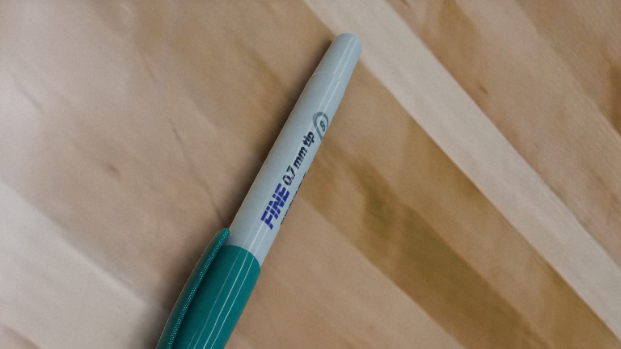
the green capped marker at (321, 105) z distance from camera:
42.2 cm
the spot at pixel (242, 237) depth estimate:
38.1 cm
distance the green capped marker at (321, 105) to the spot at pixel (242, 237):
5.4 cm
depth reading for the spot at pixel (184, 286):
36.7 cm
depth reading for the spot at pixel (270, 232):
38.7 cm
